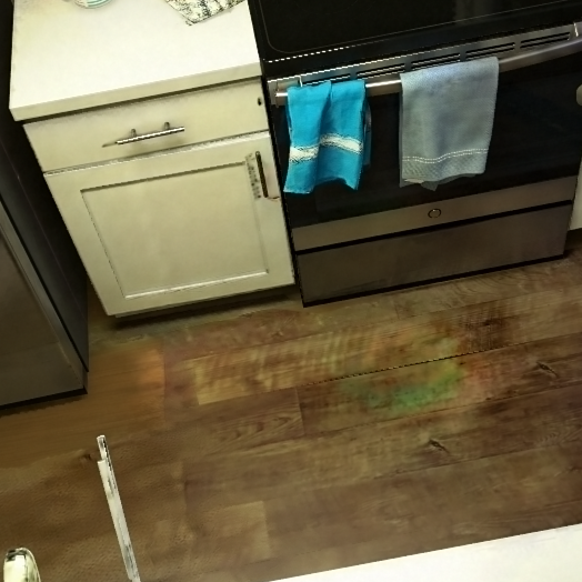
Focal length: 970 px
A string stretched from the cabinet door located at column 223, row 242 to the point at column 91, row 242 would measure 0.34 metres.
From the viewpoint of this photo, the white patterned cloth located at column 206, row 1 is 2.18 metres away.
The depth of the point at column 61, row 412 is 2.65 metres.
